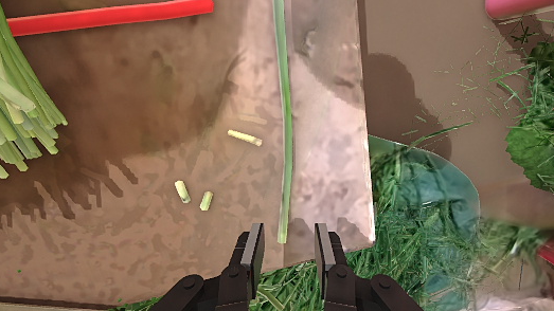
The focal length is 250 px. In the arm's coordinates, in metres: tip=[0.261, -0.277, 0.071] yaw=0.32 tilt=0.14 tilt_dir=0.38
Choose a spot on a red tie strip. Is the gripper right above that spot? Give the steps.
Red tie strip: at (85, 21)
Going straight down, the gripper lands at: (279, 189)
Offset right in the picture ≈ -0.131 m
Offset up in the picture ≈ 0.136 m
Picture right, in the arm's axes = (cos(yaw), sin(yaw)) = (cos(0.32), sin(0.32)) = (0.949, 0.315)
Picture up, in the arm's axes = (-sin(yaw), cos(yaw)) = (-0.315, 0.949)
Move = offset right × picture right + offset up × picture up = -0.131 × (0.949, 0.315) + 0.136 × (-0.315, 0.949) = (-0.167, 0.088) m
New position = tip + move = (0.261, -0.277) + (-0.167, 0.088) = (0.094, -0.189) m
Length of the move = √((-0.167)² + 0.088²) = 0.189 m
Lined up (within 0.02 m)? 0.189 ≥ 0.02, so no
